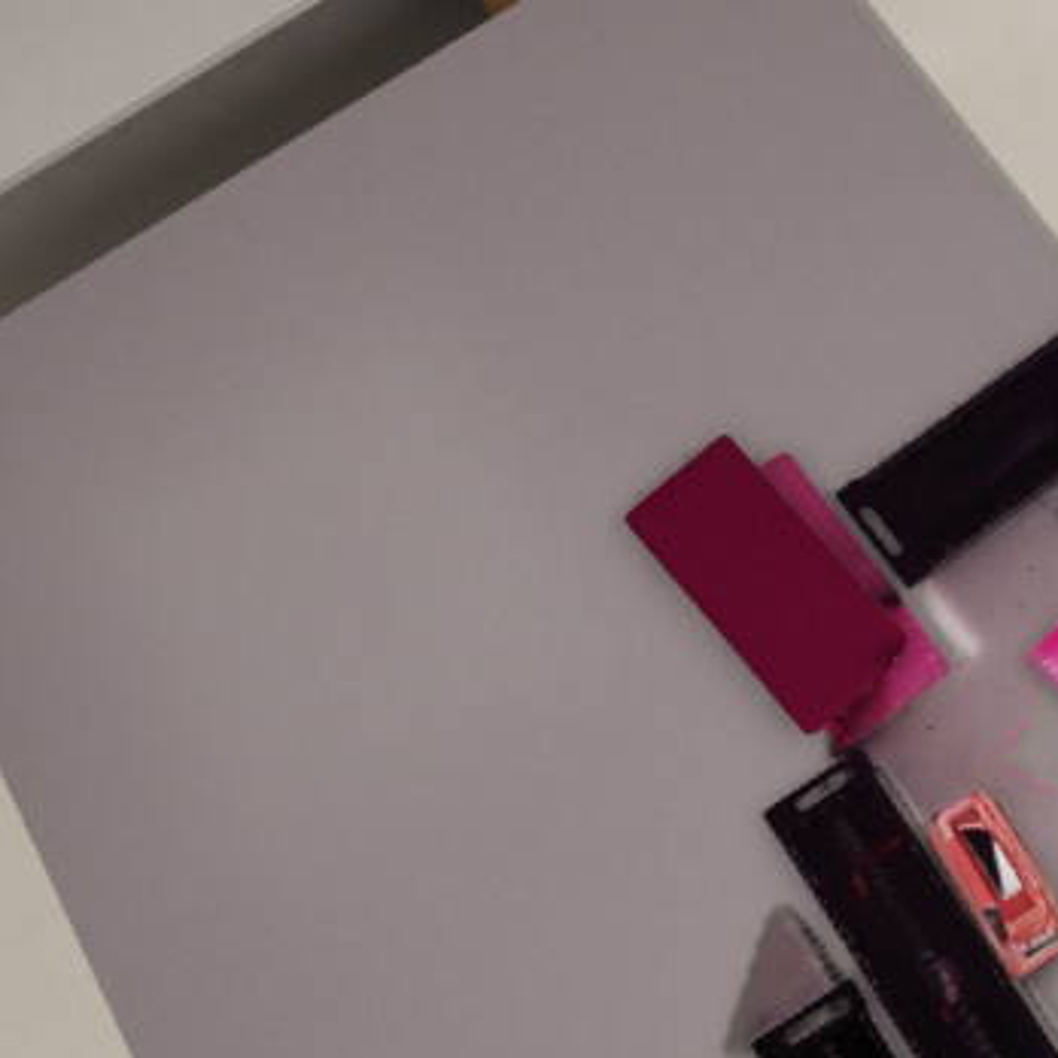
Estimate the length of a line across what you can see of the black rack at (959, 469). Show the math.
Real size ≈ 15.5 cm
Edges: (985, 388), (1056, 485)
Size in pixels = √((1056 - 985)² + (485 - 388)²) = 120 px
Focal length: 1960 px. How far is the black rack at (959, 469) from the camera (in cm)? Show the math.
Distance = focal length · real size / size in pixels = 1960 · 15.5 / 120 = 253.2 cm
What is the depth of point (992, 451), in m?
2.456
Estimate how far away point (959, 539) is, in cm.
241.8
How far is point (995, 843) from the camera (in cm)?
217.6
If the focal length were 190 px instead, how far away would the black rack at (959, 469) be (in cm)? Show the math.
Distance = focal length · real size / size in pixels = 190 · 15.5 / 120 = 24.5 cm
